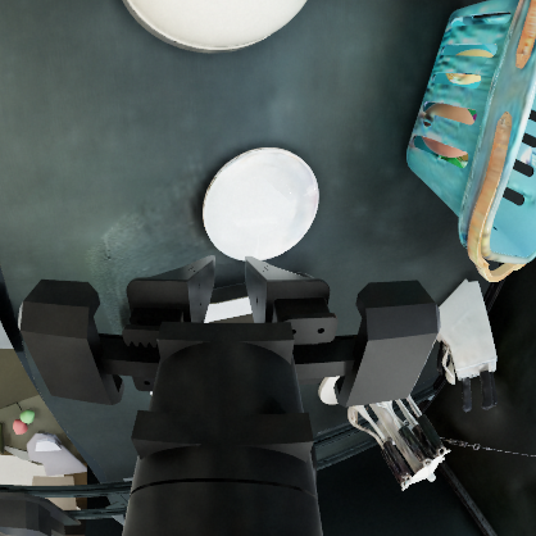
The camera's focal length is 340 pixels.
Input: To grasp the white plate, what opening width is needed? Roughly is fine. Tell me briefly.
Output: Approximately 0.10 metres.
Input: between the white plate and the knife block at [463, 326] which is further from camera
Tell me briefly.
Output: the knife block
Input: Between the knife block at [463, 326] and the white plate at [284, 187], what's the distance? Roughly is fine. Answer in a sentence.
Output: My estimate is 0.37 metres.
